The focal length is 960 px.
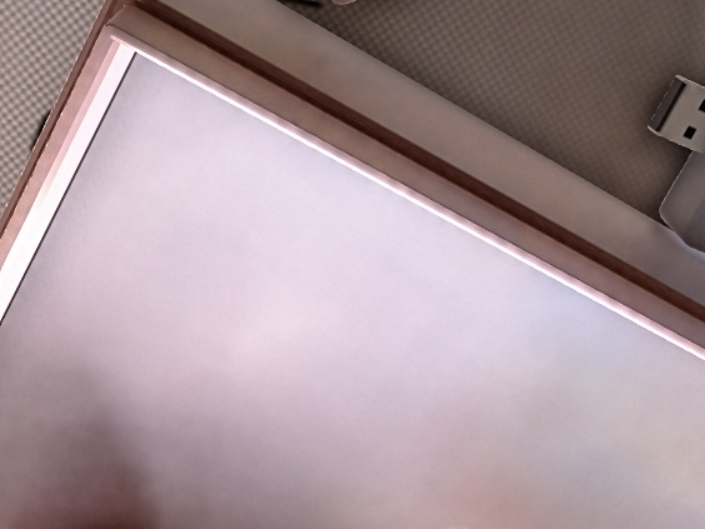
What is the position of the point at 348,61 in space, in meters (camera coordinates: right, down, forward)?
(-0.001, -0.036, 0.171)

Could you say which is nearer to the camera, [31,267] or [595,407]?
[31,267]

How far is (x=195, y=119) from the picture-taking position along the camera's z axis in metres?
0.191

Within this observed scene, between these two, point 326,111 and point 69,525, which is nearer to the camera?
point 326,111

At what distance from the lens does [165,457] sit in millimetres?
223

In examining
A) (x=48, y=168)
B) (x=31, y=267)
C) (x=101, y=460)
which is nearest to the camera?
(x=48, y=168)

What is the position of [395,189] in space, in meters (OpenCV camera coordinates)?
(0.006, -0.010, 0.130)

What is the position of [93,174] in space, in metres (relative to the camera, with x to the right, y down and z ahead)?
(-0.052, -0.018, 0.194)

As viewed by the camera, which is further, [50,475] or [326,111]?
[50,475]

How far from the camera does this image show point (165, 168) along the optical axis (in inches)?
7.65

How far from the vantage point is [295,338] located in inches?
8.34

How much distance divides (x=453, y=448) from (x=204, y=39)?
0.126m

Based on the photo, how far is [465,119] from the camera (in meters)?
0.187

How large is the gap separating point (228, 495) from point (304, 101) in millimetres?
121

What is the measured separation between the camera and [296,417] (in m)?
0.220

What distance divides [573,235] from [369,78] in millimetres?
47

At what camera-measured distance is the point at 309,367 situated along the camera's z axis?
215 millimetres

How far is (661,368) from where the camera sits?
0.220 metres

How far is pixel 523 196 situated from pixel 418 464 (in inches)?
3.78

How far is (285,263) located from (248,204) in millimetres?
15

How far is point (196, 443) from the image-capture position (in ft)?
0.728

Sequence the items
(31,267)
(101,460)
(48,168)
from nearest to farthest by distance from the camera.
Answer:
(48,168), (31,267), (101,460)

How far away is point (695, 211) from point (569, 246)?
0.055 m
